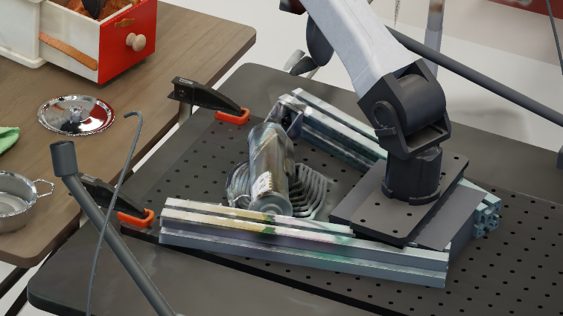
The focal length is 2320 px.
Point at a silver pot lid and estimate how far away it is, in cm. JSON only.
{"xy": [85, 111], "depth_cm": 295.3}
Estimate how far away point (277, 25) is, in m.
4.645
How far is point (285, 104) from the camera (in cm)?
288.9
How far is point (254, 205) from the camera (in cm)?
269.2
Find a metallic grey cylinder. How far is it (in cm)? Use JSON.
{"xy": [275, 164], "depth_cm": 275.1}
